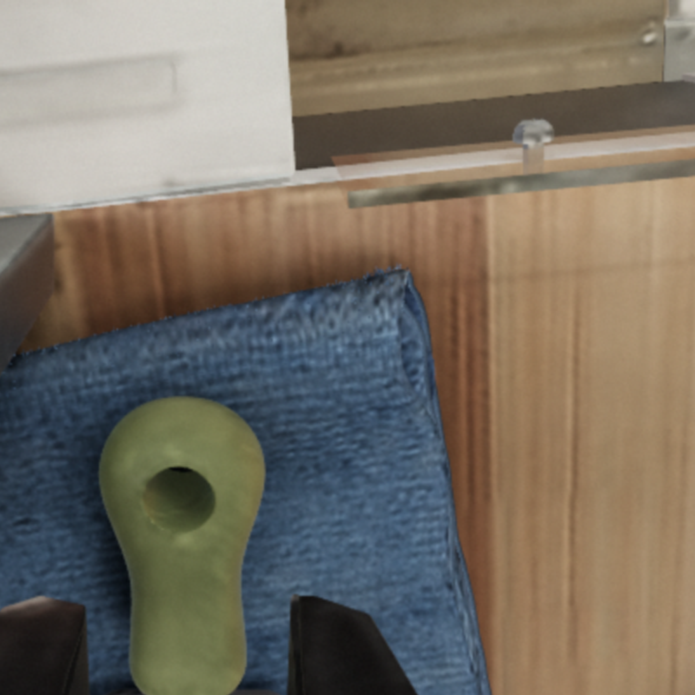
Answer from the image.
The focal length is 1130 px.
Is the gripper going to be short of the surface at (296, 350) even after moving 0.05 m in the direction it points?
no
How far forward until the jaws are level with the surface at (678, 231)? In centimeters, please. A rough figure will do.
Estimated 3 cm.
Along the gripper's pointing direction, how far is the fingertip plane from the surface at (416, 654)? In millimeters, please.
Estimated 25 mm.
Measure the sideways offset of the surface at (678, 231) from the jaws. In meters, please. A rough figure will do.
Maybe 0.07 m to the right.
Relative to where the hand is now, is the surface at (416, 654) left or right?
For the surface at (416, 654), it's right.
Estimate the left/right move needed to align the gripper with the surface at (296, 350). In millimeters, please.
Close to 15 mm to the right.
